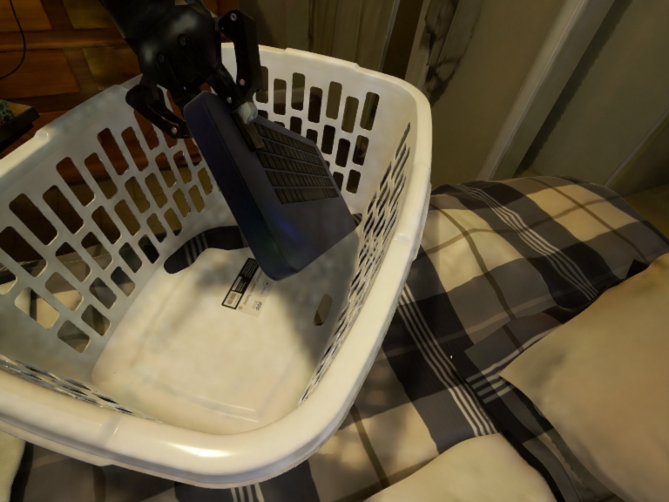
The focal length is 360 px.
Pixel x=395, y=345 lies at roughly 22.0 inches from the camera.
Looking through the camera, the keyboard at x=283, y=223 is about 12.7 inches away.
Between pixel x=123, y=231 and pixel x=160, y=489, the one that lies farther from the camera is pixel x=123, y=231.
